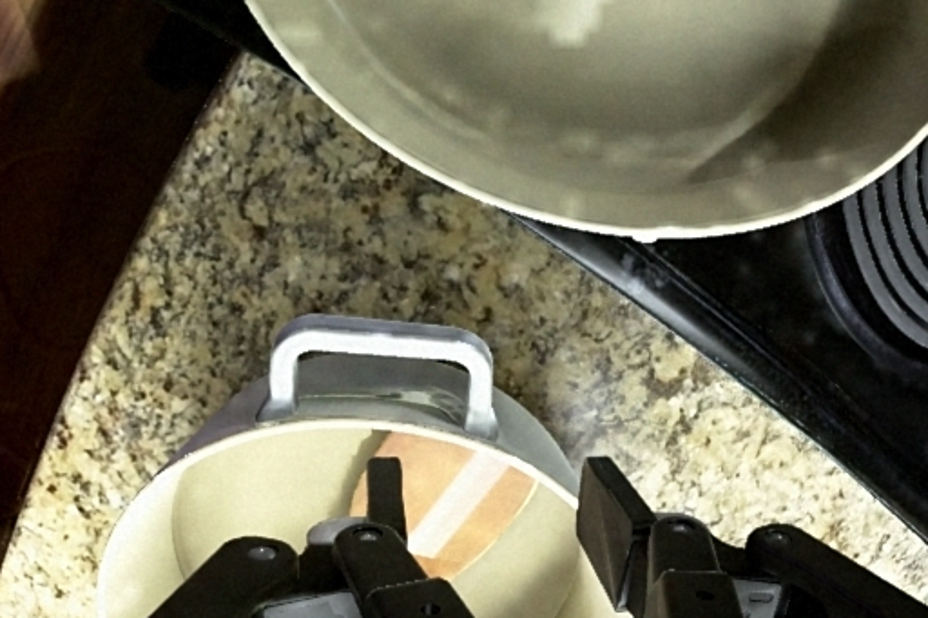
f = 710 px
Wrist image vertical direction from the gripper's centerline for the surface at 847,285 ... Up.
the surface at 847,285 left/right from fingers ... Right: 19.7 cm.
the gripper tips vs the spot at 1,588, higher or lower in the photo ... Higher.
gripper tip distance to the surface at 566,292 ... 19.5 cm.
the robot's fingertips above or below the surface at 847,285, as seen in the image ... Below.
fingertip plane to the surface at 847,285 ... 12.9 cm.
